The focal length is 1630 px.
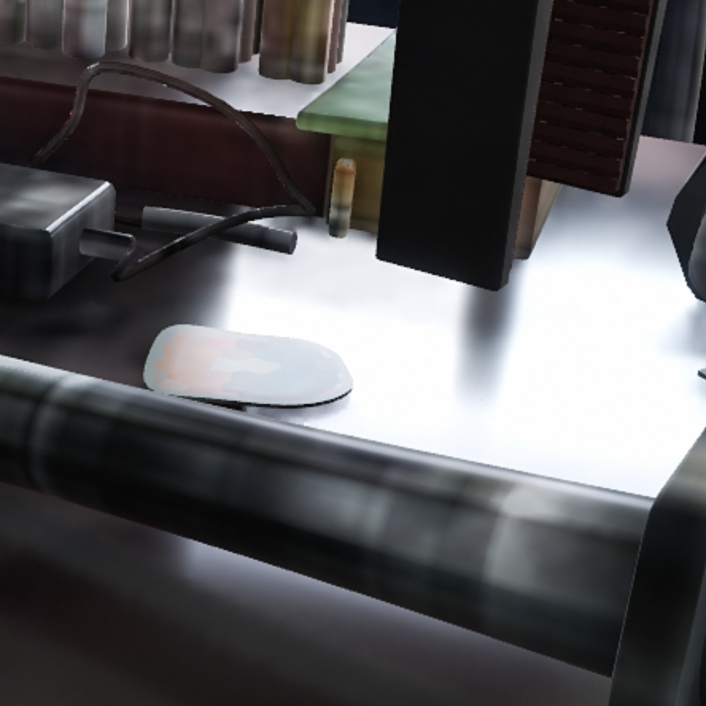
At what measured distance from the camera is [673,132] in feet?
3.55

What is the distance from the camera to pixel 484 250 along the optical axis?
26.7cm

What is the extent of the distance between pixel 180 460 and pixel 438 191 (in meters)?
0.10

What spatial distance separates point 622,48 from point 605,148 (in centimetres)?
2.0

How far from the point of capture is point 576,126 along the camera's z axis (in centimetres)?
32.3

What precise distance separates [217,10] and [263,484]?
32.7 cm

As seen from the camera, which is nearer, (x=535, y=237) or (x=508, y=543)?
(x=508, y=543)

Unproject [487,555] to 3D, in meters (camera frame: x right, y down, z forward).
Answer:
(0.026, 0.039, 0.313)

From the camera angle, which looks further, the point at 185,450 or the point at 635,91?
the point at 185,450

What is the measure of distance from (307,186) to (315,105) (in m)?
0.03

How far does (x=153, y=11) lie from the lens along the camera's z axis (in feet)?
2.05

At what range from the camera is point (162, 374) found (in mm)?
452

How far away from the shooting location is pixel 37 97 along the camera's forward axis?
0.59 metres

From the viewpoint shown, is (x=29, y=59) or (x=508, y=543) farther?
(x=29, y=59)

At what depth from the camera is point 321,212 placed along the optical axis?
594 millimetres

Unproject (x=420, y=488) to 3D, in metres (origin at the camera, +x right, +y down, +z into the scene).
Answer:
(0.013, 0.027, 0.323)

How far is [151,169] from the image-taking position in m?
0.60

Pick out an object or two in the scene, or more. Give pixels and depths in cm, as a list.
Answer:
- dark cable (218, 228): 53.7 cm
- microphone (549, 571): 30.7 cm
- black box (7, 247): 48.7 cm
